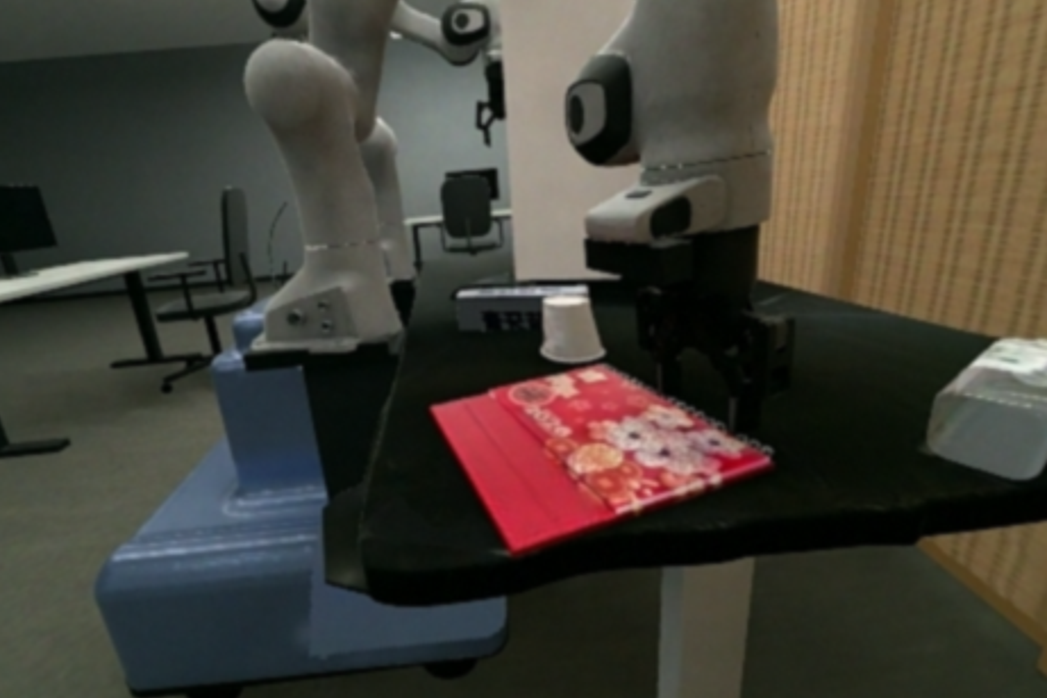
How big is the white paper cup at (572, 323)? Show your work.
Actual size: about 8.5 cm
Edges: (572, 295), (572, 361)
Apparent size = 361 - 295 = 66 px
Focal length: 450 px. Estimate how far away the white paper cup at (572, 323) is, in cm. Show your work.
Depth = focal length * actual size / apparent size = 450 * 8.5 / 66 = 58.0 cm
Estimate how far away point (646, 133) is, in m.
0.332
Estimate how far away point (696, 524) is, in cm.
28.4
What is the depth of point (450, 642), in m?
0.820
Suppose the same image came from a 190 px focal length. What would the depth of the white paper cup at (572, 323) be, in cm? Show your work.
Depth = focal length * actual size / apparent size = 190 * 8.5 / 66 = 24.5 cm
